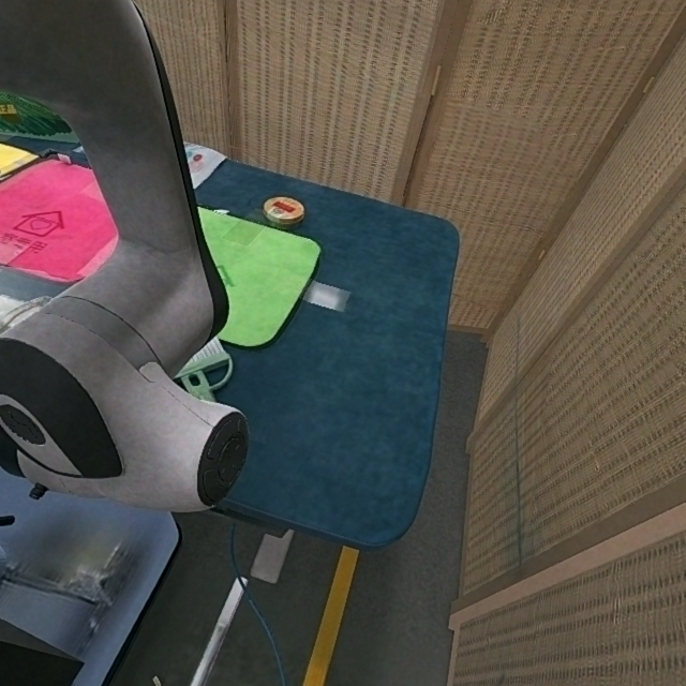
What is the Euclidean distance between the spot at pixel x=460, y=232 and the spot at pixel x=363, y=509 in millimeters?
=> 1063
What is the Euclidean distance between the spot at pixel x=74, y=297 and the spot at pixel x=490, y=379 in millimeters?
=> 1319
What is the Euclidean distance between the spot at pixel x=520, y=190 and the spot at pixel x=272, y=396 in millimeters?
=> 1035
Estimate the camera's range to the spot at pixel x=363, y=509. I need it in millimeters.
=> 456
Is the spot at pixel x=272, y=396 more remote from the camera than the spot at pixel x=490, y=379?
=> no
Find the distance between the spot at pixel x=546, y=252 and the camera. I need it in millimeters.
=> 1330
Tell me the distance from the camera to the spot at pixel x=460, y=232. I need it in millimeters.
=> 1305
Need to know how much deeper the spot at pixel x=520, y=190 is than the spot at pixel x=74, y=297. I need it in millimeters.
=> 931
